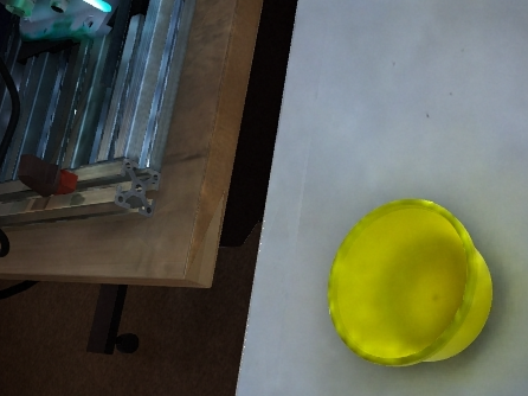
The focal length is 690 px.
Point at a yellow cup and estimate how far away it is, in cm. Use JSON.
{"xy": [397, 298], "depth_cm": 27.3}
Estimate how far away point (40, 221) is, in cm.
62.6
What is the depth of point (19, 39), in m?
0.725
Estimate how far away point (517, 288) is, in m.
0.249
